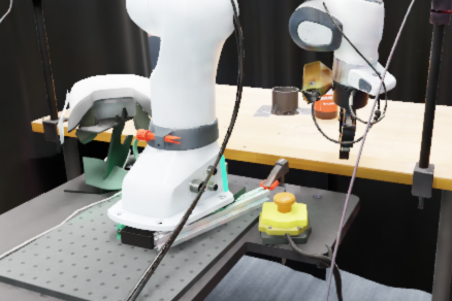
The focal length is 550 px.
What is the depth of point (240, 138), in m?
1.41
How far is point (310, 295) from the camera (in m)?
2.22
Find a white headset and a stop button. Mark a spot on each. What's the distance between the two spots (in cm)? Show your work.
White headset: pixel (97, 94), depth ≈ 107.8 cm
Stop button: pixel (290, 218), depth ≈ 94.1 cm
Gap in the image plane ≈ 44.1 cm
Depth gap = 107.8 − 94.1 = 13.7 cm
Total distance = √(gap in the image plane² + depth gap²) = √(44.1² + 13.7²) = 46.2 cm
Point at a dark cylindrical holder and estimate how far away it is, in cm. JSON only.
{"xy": [290, 96], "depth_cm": 160.8}
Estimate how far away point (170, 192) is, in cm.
88.1
